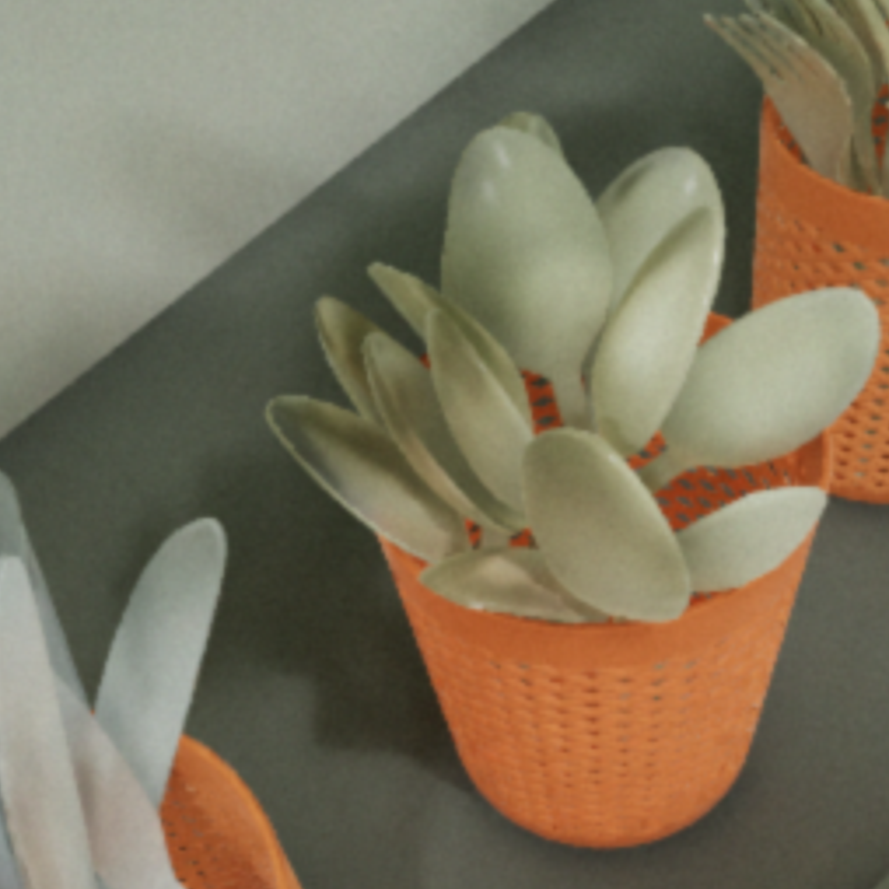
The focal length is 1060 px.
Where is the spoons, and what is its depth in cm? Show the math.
Position in the image: (498, 208)
Edges: (455, 280), (611, 280)
Size in the image = 611 - 455 = 156 px
True size ≈ 3.3 cm
Depth = focal length · true size / size in the image = 1060 · 3.3 / 156 = 22.4 cm
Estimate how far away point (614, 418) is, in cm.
20.6
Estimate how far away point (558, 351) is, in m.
0.23
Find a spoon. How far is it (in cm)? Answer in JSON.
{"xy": [761, 407], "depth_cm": 19.4}
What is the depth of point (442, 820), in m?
0.28
